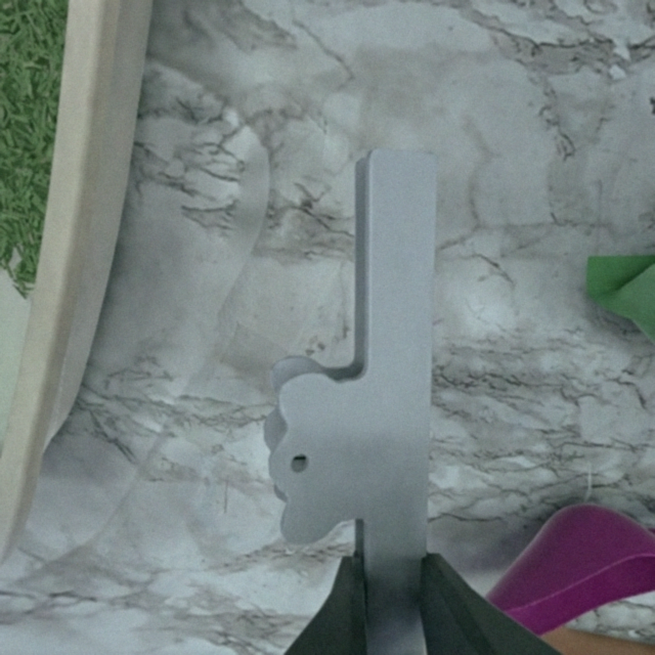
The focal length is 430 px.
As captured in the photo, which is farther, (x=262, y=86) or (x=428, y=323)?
(x=262, y=86)

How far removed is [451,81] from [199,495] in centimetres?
27.7

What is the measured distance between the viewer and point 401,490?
0.383 feet

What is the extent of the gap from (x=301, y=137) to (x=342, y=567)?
196mm

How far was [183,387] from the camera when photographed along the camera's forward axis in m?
0.25

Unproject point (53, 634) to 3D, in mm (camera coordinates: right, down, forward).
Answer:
(-187, 209, 290)

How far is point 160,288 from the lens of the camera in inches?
9.42

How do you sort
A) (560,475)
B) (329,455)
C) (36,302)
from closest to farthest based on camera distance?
(329,455) < (36,302) < (560,475)

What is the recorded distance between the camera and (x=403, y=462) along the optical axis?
0.380ft

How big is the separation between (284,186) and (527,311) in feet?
0.50

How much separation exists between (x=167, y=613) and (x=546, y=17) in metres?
0.41

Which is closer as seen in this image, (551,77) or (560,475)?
(551,77)

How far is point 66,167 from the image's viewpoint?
145mm

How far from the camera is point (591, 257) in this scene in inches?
9.17

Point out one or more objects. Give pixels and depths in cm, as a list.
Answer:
- grey bag clip (316, 445): 10.4 cm

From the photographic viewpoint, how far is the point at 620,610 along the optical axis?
0.28m

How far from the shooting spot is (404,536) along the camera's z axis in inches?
4.71

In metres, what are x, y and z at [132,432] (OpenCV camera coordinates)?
(-0.118, 0.064, 0.258)
